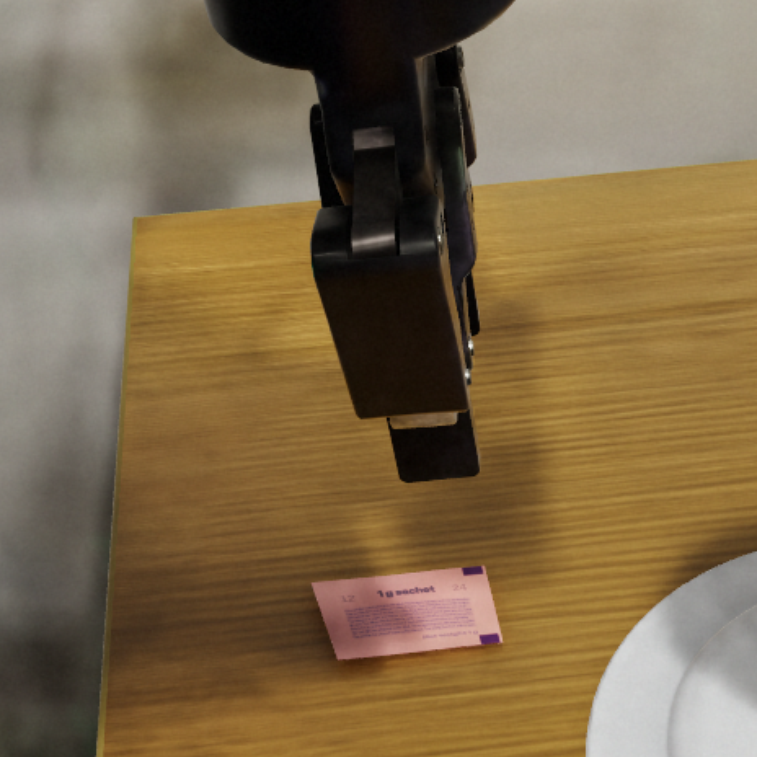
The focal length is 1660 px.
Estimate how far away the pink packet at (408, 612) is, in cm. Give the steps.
Actual span: about 5.4 cm
Edges: (324, 621), (494, 603)
Span in the image = sqrt((494 - 324)^2 + (621 - 603)^2) = 171 px
Depth = focal length * actual span / span in the image = 1660 * 5.4 / 171 = 52.4 cm
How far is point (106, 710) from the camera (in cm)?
50.3
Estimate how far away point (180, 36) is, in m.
0.701
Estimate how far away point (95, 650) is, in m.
0.916
